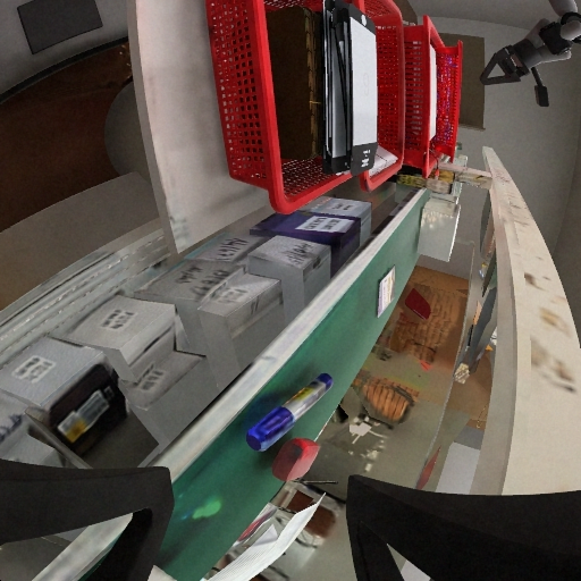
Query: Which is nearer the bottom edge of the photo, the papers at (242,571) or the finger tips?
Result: The papers at (242,571).
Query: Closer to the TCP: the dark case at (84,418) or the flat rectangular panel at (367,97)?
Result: The dark case.
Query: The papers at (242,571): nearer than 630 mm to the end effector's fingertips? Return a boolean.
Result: True
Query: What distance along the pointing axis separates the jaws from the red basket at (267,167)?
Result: 120 mm.
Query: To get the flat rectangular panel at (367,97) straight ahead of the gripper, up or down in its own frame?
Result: Up.
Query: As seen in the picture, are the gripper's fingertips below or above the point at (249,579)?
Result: Above.
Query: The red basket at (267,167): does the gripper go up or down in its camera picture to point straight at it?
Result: Up.
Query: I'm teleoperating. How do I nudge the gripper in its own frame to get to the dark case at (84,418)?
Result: Left by 149 mm, then down by 29 mm, then forward by 109 mm.
